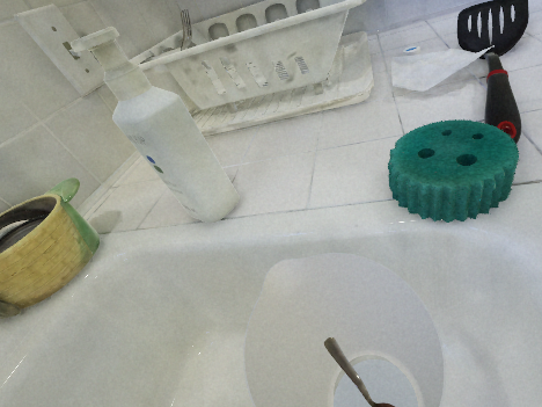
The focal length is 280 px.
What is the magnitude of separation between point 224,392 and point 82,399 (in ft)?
0.506

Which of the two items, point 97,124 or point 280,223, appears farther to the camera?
point 97,124

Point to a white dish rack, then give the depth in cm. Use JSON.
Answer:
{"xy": [295, 53], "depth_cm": 42.8}

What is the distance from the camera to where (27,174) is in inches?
16.20

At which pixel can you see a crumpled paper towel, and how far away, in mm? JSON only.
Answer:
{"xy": [434, 71], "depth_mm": 375}

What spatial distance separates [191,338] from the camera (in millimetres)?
435

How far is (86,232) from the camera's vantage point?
0.351 metres

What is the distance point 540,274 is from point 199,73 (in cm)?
51.7

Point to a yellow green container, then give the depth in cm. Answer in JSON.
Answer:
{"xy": [30, 274], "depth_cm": 30.5}

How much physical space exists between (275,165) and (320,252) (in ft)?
0.483

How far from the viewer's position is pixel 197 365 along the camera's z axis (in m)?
0.423

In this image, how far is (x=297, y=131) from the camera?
42.1cm

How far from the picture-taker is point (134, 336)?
37.5cm

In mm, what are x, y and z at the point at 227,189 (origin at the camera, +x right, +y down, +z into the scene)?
(-45, -16, 321)

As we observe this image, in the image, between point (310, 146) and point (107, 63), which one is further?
point (310, 146)

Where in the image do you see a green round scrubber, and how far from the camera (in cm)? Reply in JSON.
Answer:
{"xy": [447, 161], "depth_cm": 20.9}

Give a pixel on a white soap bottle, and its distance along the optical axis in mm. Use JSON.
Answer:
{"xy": [170, 122], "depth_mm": 261}

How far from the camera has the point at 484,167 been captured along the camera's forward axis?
0.623ft

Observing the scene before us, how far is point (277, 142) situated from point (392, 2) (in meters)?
0.500

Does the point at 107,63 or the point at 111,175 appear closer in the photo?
the point at 107,63

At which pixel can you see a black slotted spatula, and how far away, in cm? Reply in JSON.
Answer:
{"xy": [502, 102], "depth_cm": 25.5}

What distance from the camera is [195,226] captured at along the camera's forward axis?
33.5 cm

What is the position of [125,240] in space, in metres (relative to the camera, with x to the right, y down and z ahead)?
(-0.168, 0.044, 0.361)
